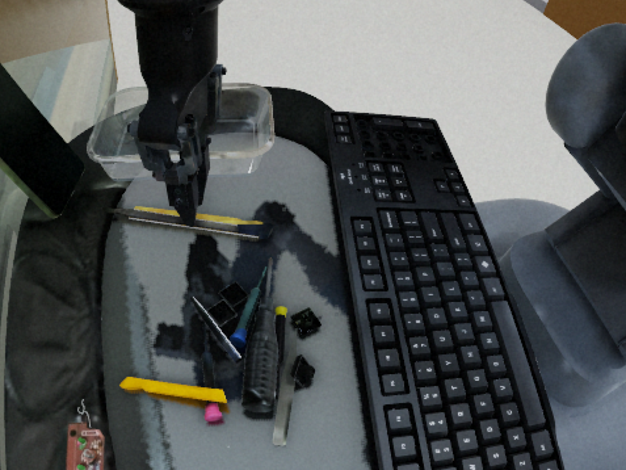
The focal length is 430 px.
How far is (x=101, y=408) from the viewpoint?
248 millimetres

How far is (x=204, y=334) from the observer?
0.959ft

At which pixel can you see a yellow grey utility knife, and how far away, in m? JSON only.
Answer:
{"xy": [253, 227], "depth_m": 0.354}

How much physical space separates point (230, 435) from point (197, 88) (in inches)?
8.70

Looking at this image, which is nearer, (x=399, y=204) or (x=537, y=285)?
(x=399, y=204)

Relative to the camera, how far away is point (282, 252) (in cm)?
35.1

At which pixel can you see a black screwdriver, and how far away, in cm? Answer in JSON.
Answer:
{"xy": [264, 360], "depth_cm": 26.7}

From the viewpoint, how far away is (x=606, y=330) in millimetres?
448

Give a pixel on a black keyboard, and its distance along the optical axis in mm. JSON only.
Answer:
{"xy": [429, 374], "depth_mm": 274}

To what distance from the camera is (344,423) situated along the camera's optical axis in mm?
264

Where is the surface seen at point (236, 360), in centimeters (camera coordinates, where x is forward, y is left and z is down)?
(28.1, 5.2, 8.4)

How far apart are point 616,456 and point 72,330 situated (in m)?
0.625

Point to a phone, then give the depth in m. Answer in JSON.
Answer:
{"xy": [8, 131], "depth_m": 0.295}

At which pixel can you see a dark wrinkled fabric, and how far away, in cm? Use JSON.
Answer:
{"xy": [54, 307], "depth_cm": 28.9}

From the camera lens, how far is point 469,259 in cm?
34.5

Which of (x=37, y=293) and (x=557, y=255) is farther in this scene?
(x=557, y=255)

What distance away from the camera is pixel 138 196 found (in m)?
0.376

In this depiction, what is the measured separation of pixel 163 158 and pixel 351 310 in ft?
0.575

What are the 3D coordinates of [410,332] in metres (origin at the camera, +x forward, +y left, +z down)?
(0.297, -0.069, 0.070)

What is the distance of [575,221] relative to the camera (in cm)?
48.7

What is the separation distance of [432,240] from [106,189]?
29.7 centimetres

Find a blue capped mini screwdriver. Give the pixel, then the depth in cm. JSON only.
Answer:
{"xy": [240, 336], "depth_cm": 28.6}
